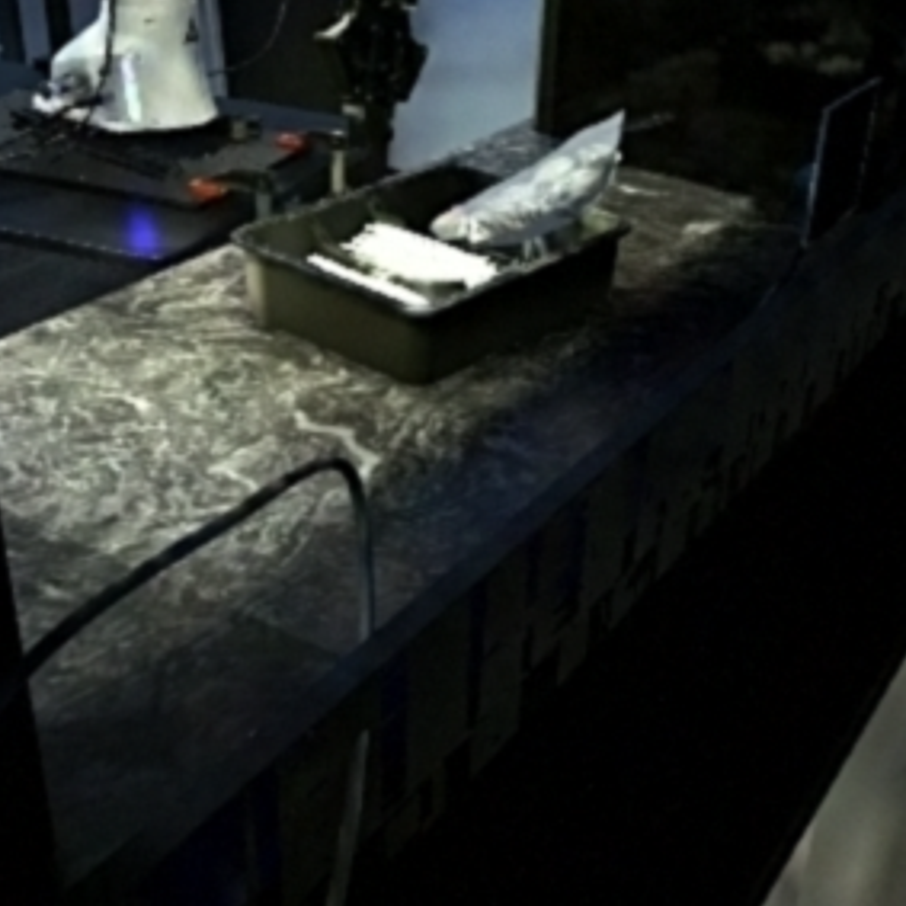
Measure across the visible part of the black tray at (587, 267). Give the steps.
Physical size ≈ 34.8 cm
Edge pixels: (270, 326), (618, 217)
Size in the image = √((618 − 270)² + (326 − 217)²) = 365 px
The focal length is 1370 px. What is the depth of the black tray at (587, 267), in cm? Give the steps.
Distance from the camera = focal length × physical size / size in the image = 1370 × 34.8 / 365 = 130.6 cm
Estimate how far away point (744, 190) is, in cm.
166.5
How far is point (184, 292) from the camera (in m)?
1.28
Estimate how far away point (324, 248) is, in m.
1.27
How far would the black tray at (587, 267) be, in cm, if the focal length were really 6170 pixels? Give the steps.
Distance from the camera = focal length × physical size / size in the image = 6170 × 34.8 / 365 = 588.3 cm
